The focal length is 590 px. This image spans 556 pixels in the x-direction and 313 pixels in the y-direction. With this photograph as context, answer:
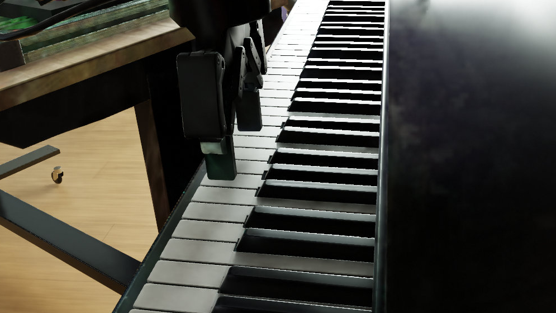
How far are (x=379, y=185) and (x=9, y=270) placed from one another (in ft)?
4.986

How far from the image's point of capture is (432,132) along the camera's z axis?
32.1cm

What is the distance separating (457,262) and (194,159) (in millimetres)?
890

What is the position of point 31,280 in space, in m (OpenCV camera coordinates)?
(-0.675, 0.341, 1.613)

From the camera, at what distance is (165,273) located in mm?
379

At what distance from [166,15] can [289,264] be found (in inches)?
28.55

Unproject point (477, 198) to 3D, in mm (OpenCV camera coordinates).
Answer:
(81, 17, 238)

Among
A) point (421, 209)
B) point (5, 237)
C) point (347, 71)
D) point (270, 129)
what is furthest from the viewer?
point (5, 237)

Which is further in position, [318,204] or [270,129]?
[270,129]

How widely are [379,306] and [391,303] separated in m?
0.084

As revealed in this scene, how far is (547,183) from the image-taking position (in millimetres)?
209

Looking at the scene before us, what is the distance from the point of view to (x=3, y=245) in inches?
70.08

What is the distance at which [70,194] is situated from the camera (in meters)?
2.024

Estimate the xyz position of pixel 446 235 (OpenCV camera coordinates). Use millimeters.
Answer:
(68, 32, 237)

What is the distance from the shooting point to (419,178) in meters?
0.294

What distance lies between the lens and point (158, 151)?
3.300 feet

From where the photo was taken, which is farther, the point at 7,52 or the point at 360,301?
the point at 7,52

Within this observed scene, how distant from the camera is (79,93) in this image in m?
0.853

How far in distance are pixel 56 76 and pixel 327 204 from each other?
0.508 metres

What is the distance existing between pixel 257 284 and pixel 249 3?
0.192m

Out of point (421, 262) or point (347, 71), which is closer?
point (421, 262)

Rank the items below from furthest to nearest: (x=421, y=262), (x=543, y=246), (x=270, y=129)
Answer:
(x=270, y=129)
(x=421, y=262)
(x=543, y=246)

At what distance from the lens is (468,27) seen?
397 millimetres
